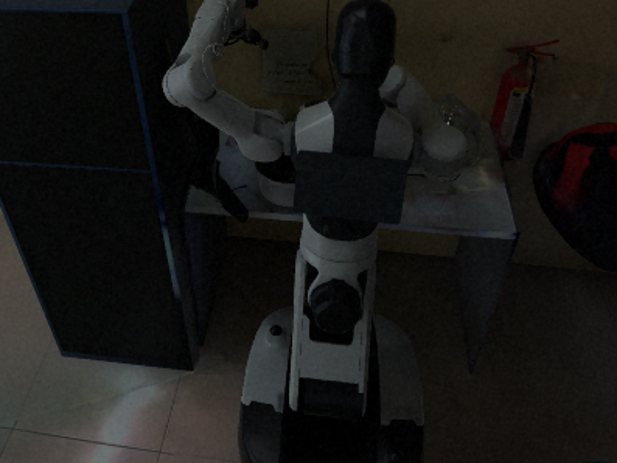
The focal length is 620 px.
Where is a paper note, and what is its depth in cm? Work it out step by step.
Position in the image: (282, 75)
Edges: (262, 61), (312, 63)
Span in pixels = sqrt((312 - 262)^2 + (63 - 61)^2) = 50 px
Physical span: about 19.7 cm
Depth = focal length * physical span / span in pixels = 620 * 19.7 / 50 = 244.3 cm
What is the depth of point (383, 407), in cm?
201.1
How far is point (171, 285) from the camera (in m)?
2.19
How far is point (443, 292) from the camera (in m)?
2.81
